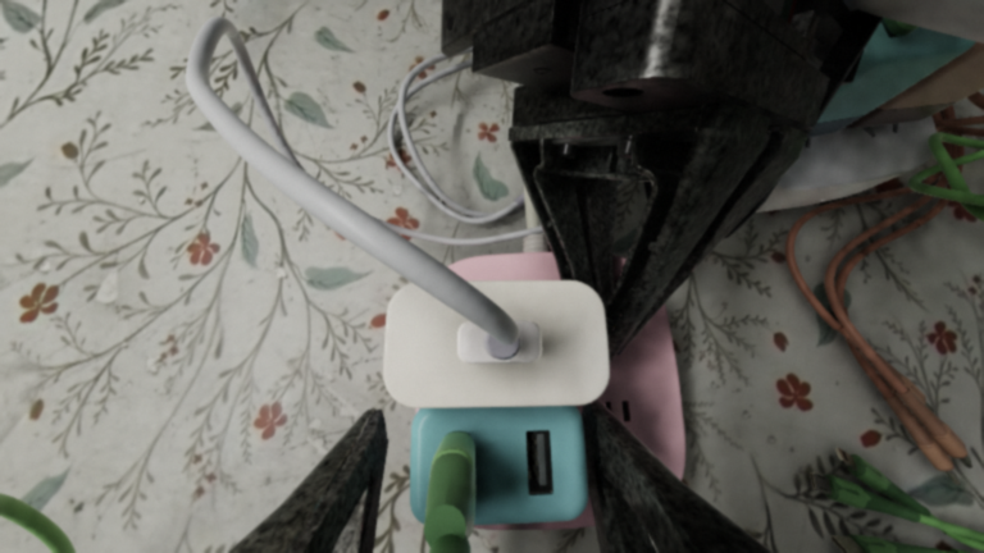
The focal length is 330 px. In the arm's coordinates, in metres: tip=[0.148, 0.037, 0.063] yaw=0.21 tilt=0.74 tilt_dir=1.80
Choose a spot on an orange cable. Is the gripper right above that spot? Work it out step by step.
Orange cable: pixel (902, 389)
Spot straight below the gripper: (485, 407)
Offset right in the picture: about 0.180 m
Offset up in the picture: about -0.004 m
Picture right, in the arm's axes = (cos(yaw), sin(yaw)) = (cos(0.21), sin(0.21)) = (0.978, 0.208)
Picture up, in the arm's axes = (-sin(yaw), cos(yaw)) = (-0.208, 0.978)
Move = offset right * picture right + offset up * picture up = 0.180 * (0.978, 0.208) + (-0.004) * (-0.208, 0.978) = (0.177, 0.034) m
New position = tip + move = (0.148, 0.037) + (0.177, 0.034) = (0.325, 0.071) m
Length of the move = sqrt(0.177^2 + 0.034^2) = 0.180 m
Lined up (within 0.02 m)? 0.180 >= 0.02, so no
